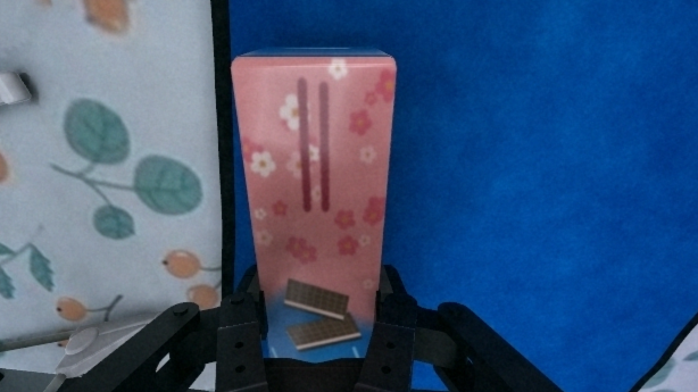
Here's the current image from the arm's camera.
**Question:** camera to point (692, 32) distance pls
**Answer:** 13.7 centimetres

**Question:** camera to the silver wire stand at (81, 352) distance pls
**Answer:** 18.6 centimetres

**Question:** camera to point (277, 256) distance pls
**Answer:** 12.1 centimetres

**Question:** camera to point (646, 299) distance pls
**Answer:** 20.9 centimetres

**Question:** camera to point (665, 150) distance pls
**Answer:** 16.2 centimetres

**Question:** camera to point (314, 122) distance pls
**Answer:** 9.8 centimetres

